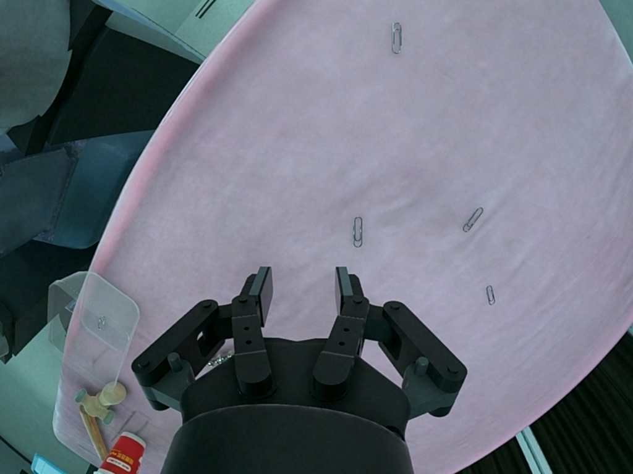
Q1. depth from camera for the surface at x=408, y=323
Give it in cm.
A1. 13 cm

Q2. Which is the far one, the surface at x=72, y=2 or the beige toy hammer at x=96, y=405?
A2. the beige toy hammer at x=96, y=405

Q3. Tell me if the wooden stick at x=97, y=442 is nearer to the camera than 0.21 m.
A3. no

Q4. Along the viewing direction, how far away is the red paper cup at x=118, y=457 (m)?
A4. 0.34 m

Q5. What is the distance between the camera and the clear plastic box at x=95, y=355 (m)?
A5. 0.30 m

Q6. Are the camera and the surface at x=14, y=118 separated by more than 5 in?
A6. yes

